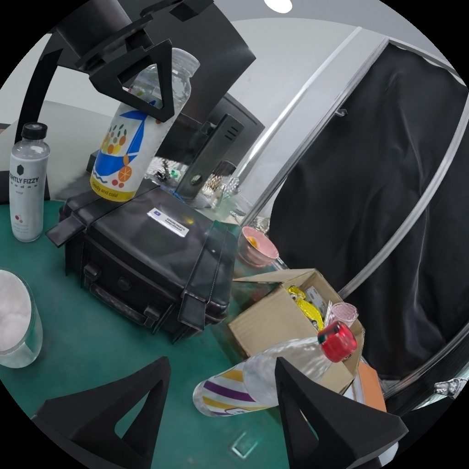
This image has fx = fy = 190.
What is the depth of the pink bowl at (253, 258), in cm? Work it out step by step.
Real size: about 13.0 cm
Edges: (240, 233), (270, 262)
Size in pixels = sqrt((270 - 240)^2 + (262 - 233)^2) = 42 px
Distance from the camera = focal length * real size / size in pixels = 190 * 13.0 / 42 = 58.8 cm
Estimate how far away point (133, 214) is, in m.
0.241
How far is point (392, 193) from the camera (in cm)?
46.1
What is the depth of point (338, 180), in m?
0.655
